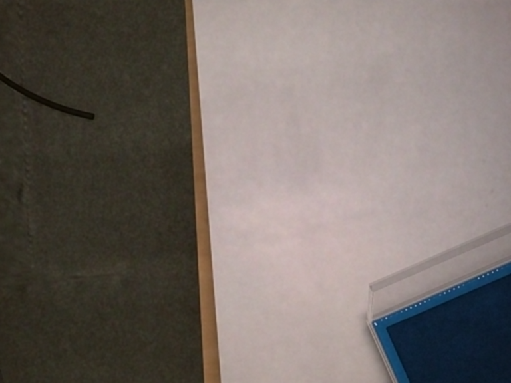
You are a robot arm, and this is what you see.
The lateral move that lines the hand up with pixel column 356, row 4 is 6.9 centimeters to the right.
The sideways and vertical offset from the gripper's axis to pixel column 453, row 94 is 13.9 centimeters to the right and 2.7 centimeters down.
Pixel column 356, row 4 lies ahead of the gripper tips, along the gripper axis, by 34.0 centimeters.
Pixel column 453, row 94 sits 33.7 centimeters from the gripper's fingertips.
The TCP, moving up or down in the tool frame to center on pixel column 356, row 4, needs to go 3.1 centimeters up.
